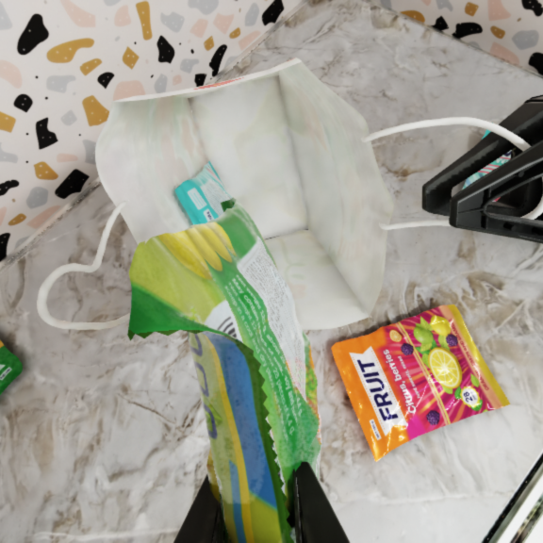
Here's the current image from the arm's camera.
The sideways and vertical offset from the gripper's axis to the white paper bag located at 278,126 is 2.5 cm to the right and 7.5 cm up.
Looking down the gripper's axis, the fingertips are behind the white paper bag located at 278,126 by 44.1 cm.
